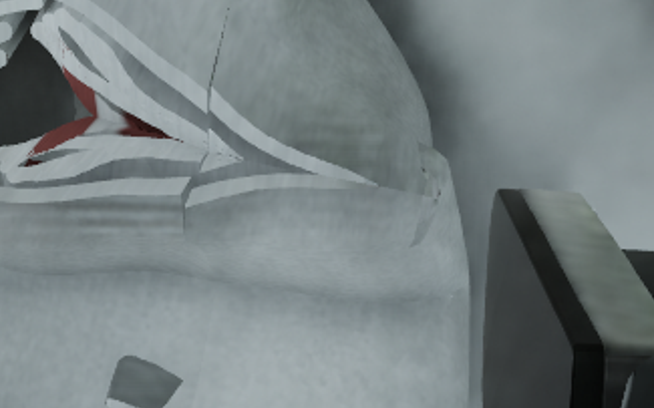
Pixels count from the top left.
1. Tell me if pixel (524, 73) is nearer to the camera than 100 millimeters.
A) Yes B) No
B) No
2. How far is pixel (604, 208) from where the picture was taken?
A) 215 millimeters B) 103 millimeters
A) 215 millimeters
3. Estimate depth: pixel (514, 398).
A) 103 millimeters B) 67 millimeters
A) 103 millimeters
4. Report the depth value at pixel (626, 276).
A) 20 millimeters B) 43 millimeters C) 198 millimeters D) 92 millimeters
D) 92 millimeters
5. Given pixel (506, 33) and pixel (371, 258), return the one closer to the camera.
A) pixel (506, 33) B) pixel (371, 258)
B) pixel (371, 258)
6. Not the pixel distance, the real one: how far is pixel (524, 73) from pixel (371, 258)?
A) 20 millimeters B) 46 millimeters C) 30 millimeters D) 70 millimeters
B) 46 millimeters
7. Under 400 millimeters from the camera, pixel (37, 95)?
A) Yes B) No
A) Yes
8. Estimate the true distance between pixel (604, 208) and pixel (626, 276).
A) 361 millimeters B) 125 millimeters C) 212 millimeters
B) 125 millimeters
